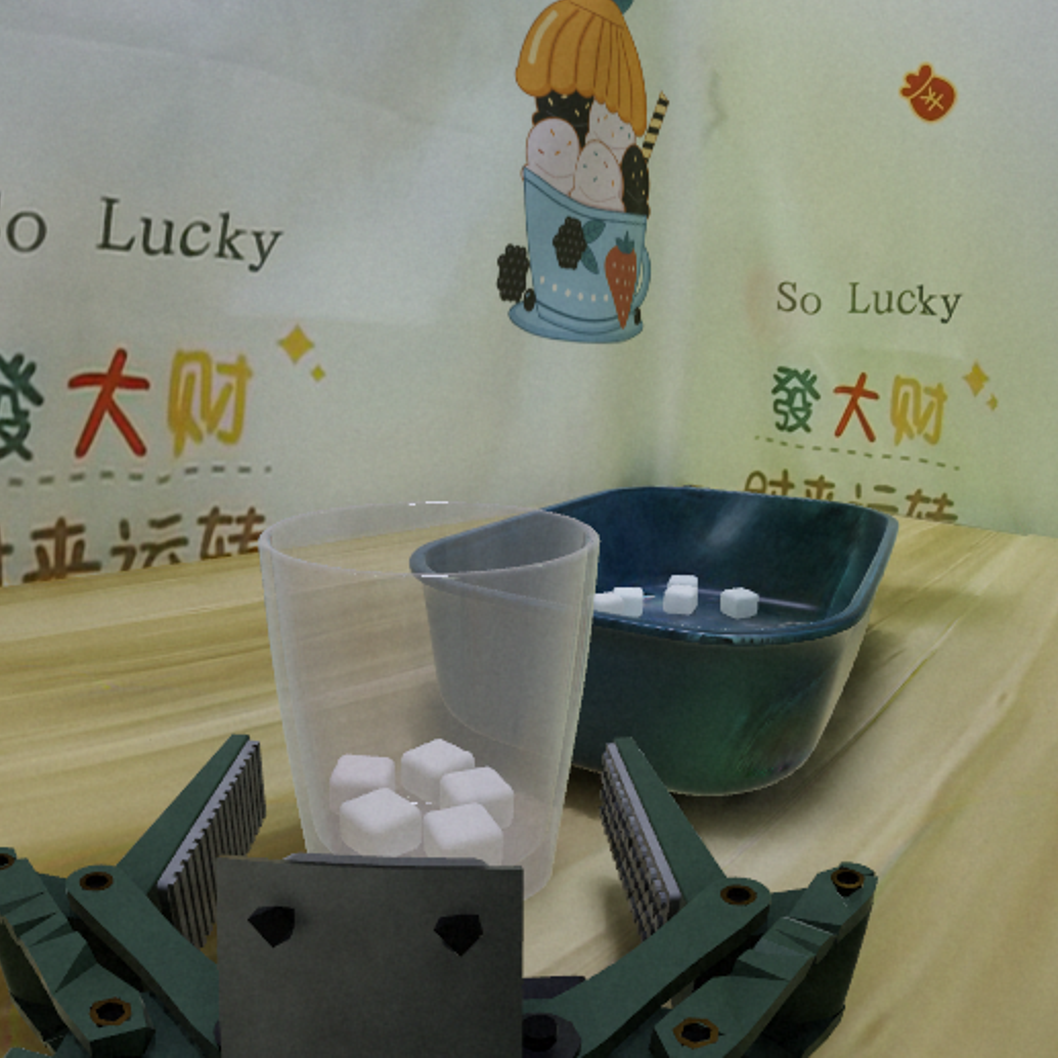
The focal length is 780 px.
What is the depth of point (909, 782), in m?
0.220
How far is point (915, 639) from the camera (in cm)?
35.2
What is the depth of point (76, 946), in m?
0.089
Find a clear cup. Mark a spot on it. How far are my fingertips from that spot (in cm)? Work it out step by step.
Where the fingertips would meet: pixel (432, 761), depth ≈ 19.8 cm
Clear cup: pixel (459, 598), depth ≈ 14.6 cm
Ahead = object depth - fingertip depth = 14.6 - 19.8 = -5.2 cm
Right of the fingertips ≈ 0.7 cm
Down from the fingertips ≈ -5.3 cm
Total distance = sqrt(ahead^2 + right^2 + down^2) = sqrt((-5.2)^2 + 0.7^2 + (-5.3)^2) = 7.5 cm
